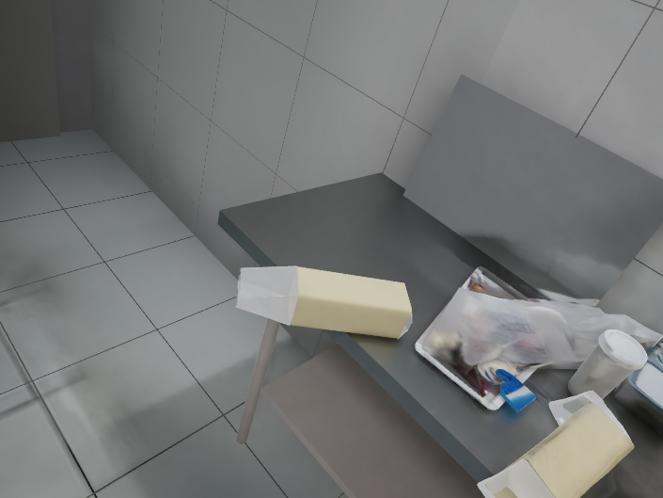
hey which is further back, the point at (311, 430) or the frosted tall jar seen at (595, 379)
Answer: the point at (311, 430)
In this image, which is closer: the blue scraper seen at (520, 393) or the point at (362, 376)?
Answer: the blue scraper seen at (520, 393)
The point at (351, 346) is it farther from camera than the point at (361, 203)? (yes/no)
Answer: no
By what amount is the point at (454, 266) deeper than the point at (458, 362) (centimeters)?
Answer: 28.2cm
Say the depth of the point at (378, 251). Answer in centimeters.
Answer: 115.7cm
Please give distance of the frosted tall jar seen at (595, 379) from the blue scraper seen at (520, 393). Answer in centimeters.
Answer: 14.8cm
